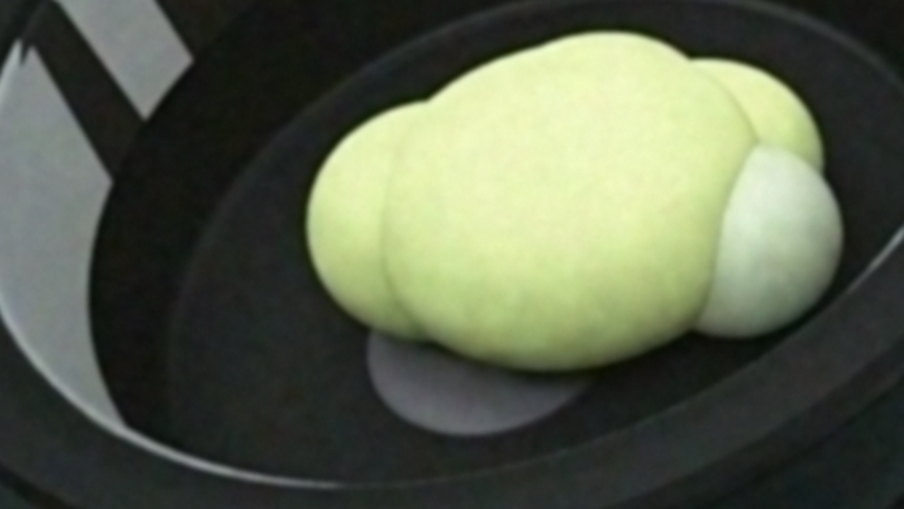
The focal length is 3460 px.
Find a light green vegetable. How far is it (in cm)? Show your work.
Location: (488, 231)
Edges: (313, 254), (821, 155)
Size in pixels = √((821 - 313)² + (254 - 155)²) = 518 px
Physical size ≈ 4.8 cm
Distance from the camera = focal length · physical size / size in pixels = 3460 · 4.8 / 518 = 32.1 cm
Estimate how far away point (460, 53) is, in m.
0.36
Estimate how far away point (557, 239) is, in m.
0.30
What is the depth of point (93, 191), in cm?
33.1
